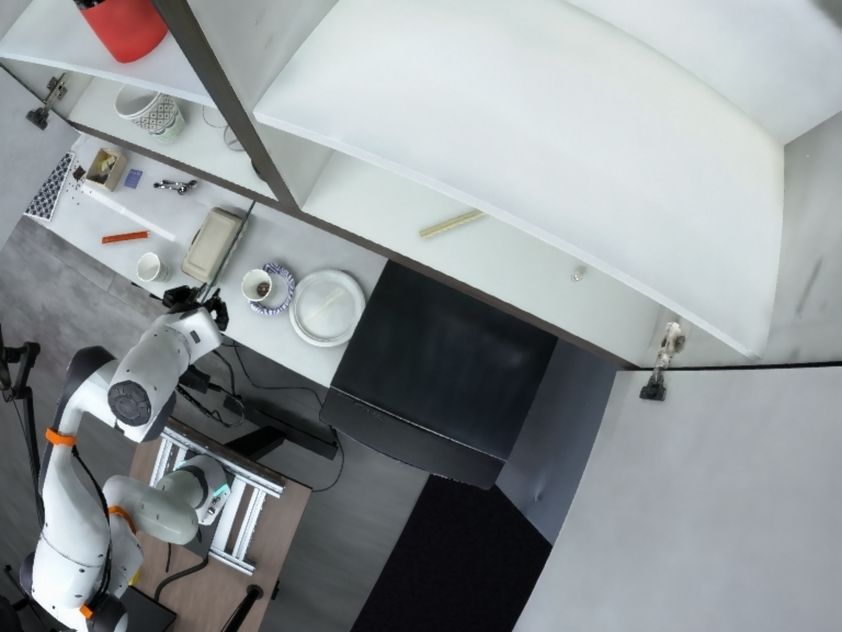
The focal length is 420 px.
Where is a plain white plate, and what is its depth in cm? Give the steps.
Location: (326, 303)
Edges: (309, 343), (341, 272)
Size in pixels = sqrt((341 - 309)^2 + (343 - 272)^2) = 78 px
Actual size ≈ 22.8 cm
Depth = focal length * actual size / size in pixels = 420 * 22.8 / 78 = 122.8 cm
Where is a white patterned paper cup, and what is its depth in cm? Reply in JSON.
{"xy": [155, 123], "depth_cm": 50.8}
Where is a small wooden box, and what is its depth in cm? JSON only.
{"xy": [113, 181], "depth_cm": 119.8}
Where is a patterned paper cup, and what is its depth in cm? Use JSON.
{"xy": [248, 284], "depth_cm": 113.3}
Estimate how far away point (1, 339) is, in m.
0.628
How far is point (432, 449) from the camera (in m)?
0.763
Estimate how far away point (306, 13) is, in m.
0.318
